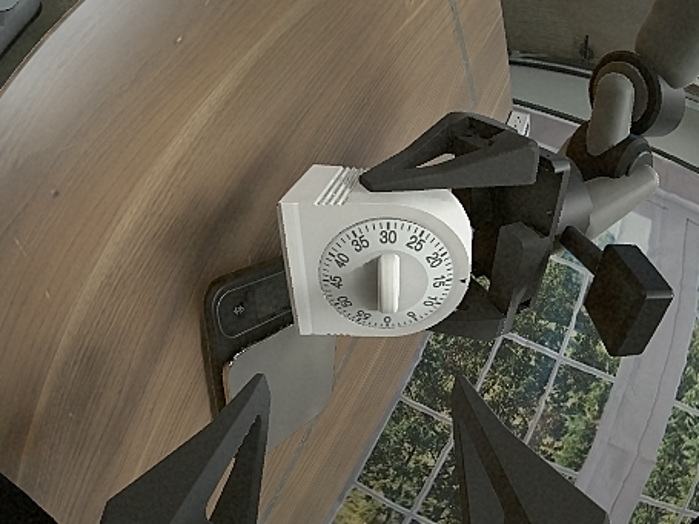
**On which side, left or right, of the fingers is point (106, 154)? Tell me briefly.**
Hmm, left.

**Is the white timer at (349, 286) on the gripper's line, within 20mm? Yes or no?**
yes

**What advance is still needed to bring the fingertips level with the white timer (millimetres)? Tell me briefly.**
53mm or so.

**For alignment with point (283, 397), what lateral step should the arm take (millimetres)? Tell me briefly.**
About 82mm left.

